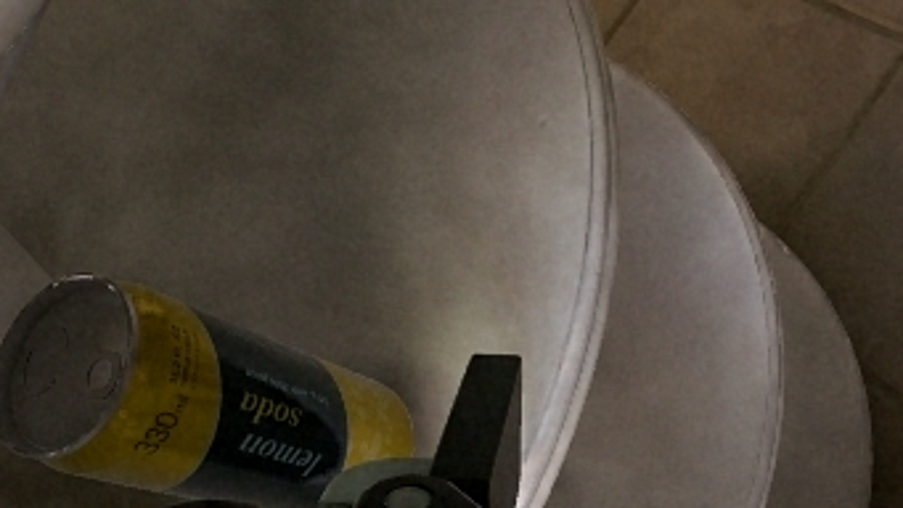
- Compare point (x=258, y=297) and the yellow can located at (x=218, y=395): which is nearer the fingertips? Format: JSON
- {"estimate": "yellow can located at (x=218, y=395)"}
